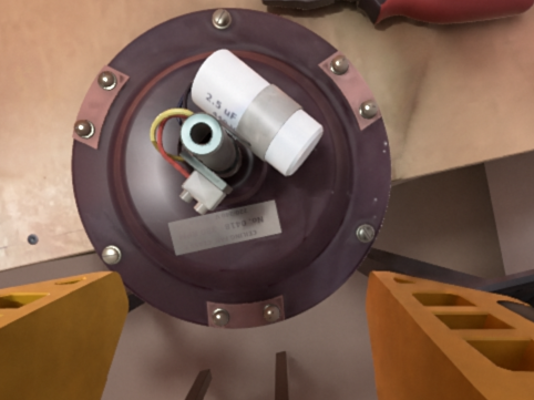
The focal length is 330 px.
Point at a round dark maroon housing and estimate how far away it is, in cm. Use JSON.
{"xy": [171, 142], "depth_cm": 16.7}
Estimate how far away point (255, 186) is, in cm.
15.8
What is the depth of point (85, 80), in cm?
23.1
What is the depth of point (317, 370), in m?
1.07
